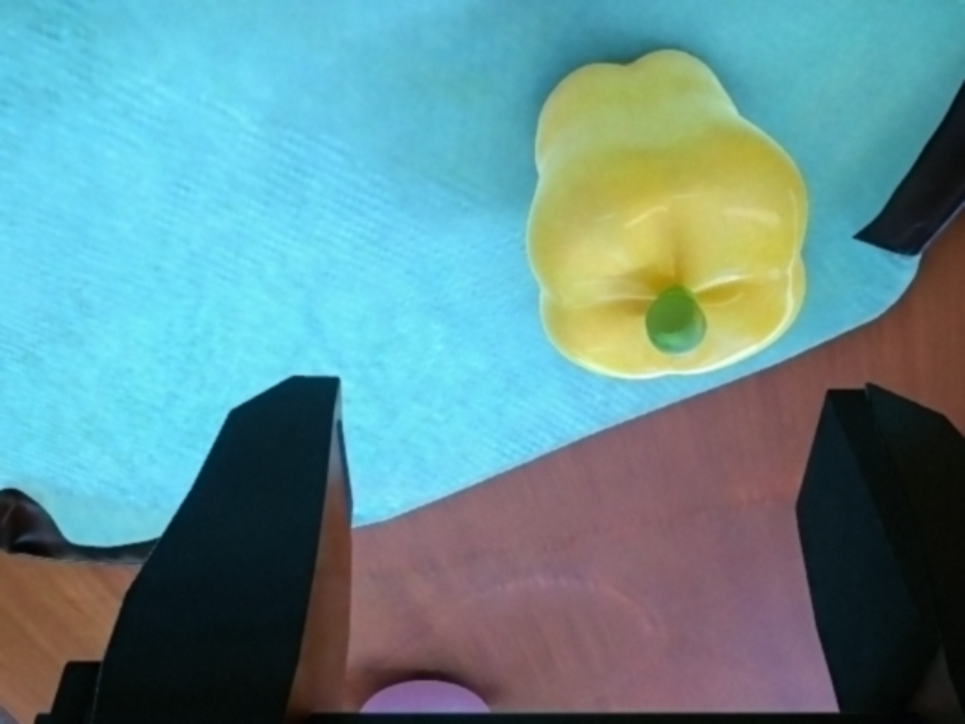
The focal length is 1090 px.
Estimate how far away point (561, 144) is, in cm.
18.5
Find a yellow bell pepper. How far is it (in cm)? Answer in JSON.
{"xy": [632, 258], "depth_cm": 17.1}
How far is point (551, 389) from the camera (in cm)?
26.1
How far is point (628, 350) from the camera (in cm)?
18.4
